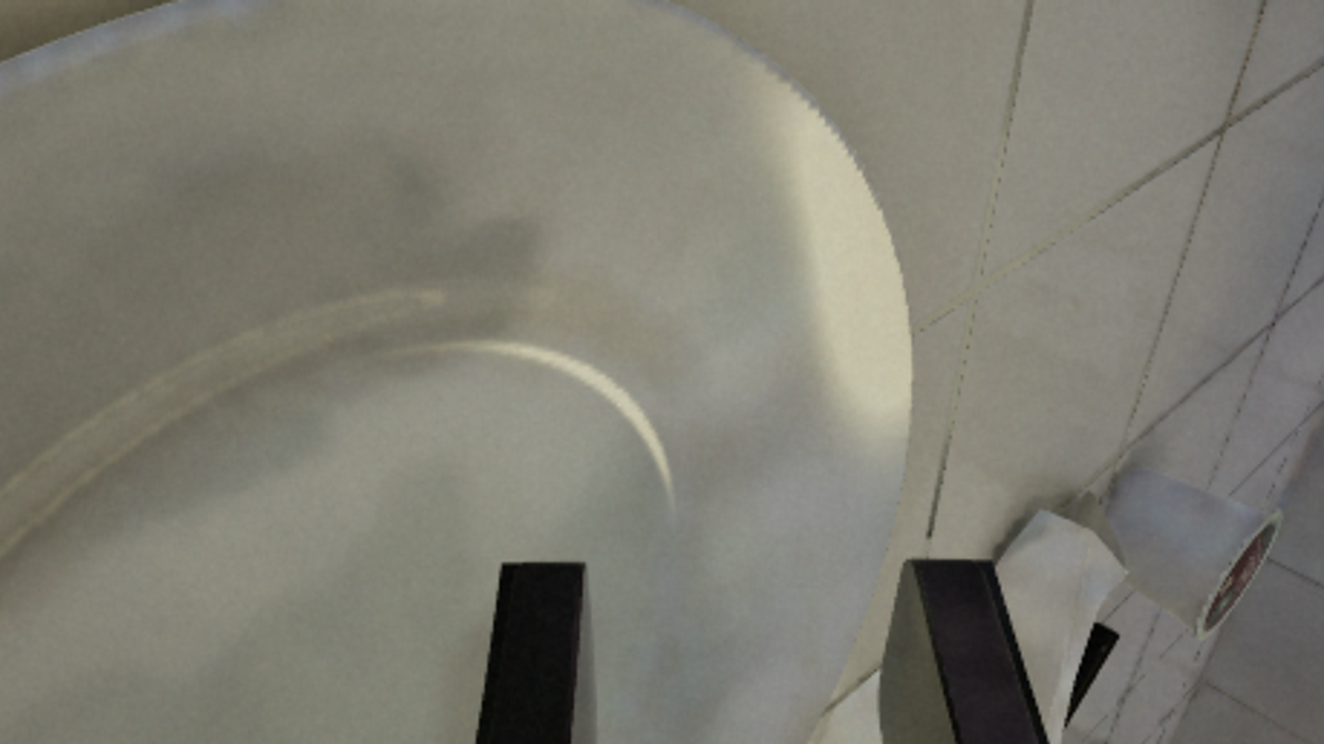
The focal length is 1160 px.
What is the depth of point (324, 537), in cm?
14.0
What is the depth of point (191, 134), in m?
0.089
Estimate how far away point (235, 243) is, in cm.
10.0
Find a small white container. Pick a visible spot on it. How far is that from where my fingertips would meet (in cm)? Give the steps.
Where the fingertips would meet: pixel (745, 631), depth: about 10.7 cm
Small white container: pixel (1178, 537), depth: about 37.2 cm
Ahead = object depth - fingertip depth = 37.2 - 10.7 = 26.5 cm
Right of the fingertips: about 15.6 cm
Down from the fingertips: about -0.4 cm
Distance = sqrt(ahead^2 + right^2 + down^2) = sqrt(26.5^2 + 15.6^2 + (-0.4)^2) = 30.8 cm
